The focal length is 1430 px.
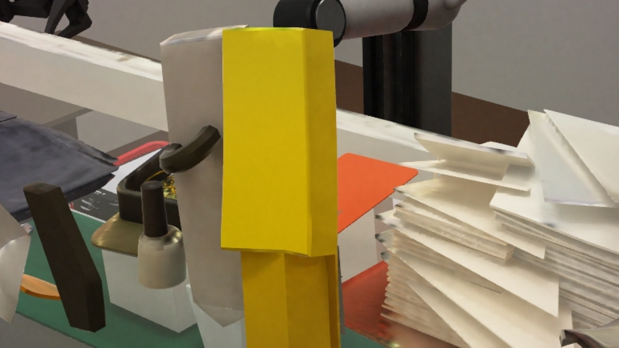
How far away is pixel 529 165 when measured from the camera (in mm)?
885

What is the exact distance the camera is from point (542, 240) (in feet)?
2.711

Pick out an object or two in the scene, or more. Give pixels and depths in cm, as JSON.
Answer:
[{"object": "yellow block", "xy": [280, 238], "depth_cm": 80.2}, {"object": "small bottle", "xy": [160, 258], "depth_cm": 94.8}]

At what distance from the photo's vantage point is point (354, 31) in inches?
62.55

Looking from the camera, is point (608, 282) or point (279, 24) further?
point (279, 24)

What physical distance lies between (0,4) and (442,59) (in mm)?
705

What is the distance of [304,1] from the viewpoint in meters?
1.535

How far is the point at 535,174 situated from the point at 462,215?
55 millimetres

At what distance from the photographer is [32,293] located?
852 mm

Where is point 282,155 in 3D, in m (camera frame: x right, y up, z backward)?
(-0.015, 0.010, -0.801)

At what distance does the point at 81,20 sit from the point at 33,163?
623 millimetres

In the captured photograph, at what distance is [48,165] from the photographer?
1132 mm

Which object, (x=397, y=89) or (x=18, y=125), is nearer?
(x=18, y=125)

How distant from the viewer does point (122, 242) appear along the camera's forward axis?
1.017m

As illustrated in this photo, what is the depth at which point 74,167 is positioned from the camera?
44.25 inches

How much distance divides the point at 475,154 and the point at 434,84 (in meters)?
1.270

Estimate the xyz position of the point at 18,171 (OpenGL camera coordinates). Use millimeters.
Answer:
(-229, 2, -1125)
